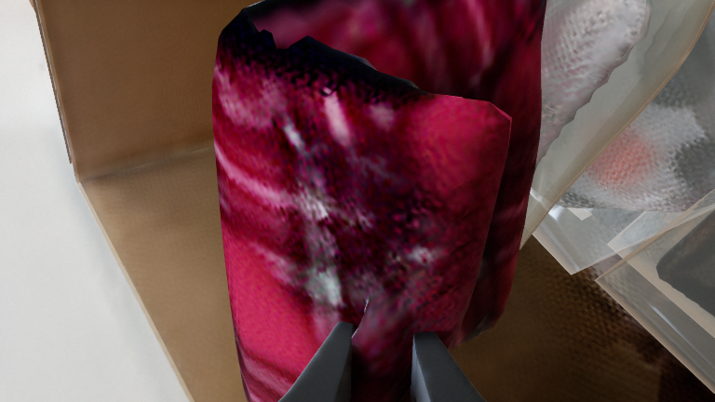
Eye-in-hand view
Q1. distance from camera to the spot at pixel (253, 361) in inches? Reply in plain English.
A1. I'd say 5.5 inches.

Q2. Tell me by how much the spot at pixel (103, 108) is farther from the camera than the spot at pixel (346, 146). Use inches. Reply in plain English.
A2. It's 6.6 inches deeper.

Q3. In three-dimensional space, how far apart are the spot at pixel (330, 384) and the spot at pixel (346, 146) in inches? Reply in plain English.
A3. They're about 1.5 inches apart.

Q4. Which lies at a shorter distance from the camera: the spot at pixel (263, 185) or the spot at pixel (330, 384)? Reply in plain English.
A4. It looks like the spot at pixel (330, 384) is nearer.

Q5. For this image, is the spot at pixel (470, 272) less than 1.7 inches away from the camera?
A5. no

